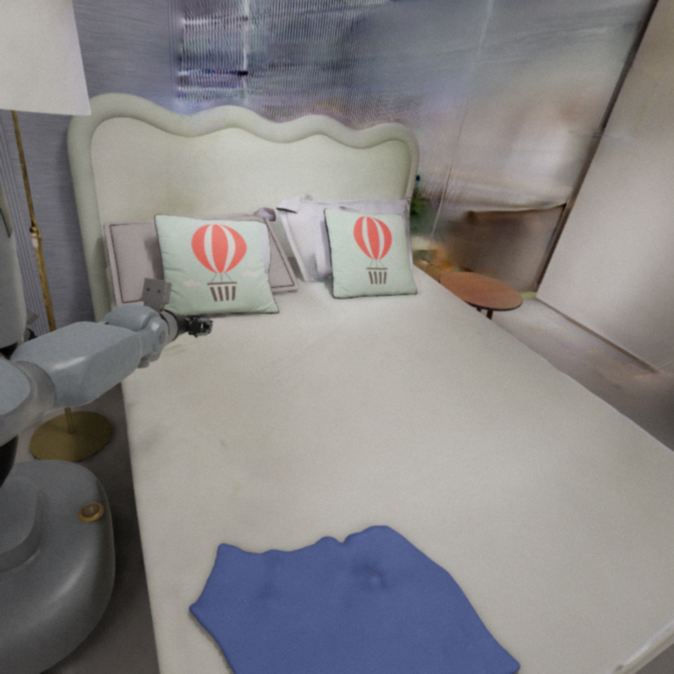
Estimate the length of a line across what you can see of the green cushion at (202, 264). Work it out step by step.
Actual size ~ 41.2 cm
Opposite edges: (161, 265), (270, 263)
Size in pixels = sqrt((270 - 161)**2 + (265 - 263)**2) = 109 px
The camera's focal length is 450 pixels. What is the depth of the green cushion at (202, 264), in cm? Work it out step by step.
Depth = focal length * actual size / size in pixels = 450 * 41.2 / 109 = 170.1 cm
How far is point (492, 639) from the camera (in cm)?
82.5
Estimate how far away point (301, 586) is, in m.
0.859
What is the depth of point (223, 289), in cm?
167.4
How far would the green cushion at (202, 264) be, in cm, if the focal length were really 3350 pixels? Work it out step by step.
Depth = focal length * actual size / size in pixels = 3350 * 41.2 / 109 = 1266.2 cm
